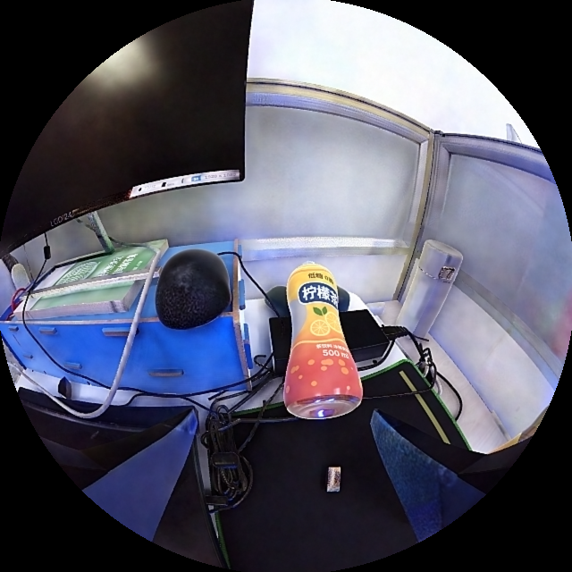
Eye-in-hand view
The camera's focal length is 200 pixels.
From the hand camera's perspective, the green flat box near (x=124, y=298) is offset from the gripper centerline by 0.05 m up.
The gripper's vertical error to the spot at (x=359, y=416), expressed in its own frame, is 0.09 m down.
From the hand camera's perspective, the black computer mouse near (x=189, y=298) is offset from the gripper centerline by 0.05 m up.
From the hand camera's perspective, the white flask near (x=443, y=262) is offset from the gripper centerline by 0.09 m up.
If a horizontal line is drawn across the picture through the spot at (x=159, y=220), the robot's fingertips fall below it.
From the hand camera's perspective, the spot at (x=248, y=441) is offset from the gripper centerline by 0.09 m down.
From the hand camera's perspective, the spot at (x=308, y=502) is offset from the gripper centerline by 0.13 m down.
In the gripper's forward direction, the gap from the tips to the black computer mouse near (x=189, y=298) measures 0.06 m.
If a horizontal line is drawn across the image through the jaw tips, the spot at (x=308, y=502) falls below it.
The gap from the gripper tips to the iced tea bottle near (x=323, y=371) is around 0.07 m.
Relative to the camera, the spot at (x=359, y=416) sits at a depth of 0.18 m.
